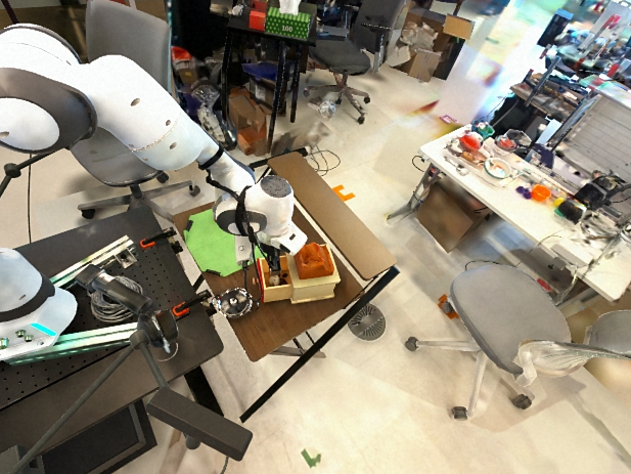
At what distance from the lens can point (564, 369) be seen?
1227 mm

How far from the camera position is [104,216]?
78.36 inches

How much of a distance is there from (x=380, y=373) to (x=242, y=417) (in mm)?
712

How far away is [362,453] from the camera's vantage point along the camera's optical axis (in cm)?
144.7

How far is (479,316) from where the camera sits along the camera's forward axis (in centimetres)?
139.6

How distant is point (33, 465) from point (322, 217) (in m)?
0.958

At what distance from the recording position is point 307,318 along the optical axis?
1.036 m

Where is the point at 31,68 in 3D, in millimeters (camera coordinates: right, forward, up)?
(-340, 389, 202)

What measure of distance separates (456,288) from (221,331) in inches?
46.72

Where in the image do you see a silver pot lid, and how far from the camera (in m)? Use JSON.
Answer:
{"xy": [237, 305], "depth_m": 0.995}

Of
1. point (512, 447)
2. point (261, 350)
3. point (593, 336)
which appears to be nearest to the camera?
point (261, 350)

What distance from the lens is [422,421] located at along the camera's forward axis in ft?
5.127

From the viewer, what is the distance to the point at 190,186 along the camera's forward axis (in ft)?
7.062

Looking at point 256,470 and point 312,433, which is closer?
point 256,470

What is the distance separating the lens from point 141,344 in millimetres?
695

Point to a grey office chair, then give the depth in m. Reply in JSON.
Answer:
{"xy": [494, 318], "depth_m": 1.403}

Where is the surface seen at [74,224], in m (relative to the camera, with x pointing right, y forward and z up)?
(-1.433, 1.924, 0.072)

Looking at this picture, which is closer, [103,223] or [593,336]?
[103,223]

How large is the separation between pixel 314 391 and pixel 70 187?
196.6cm
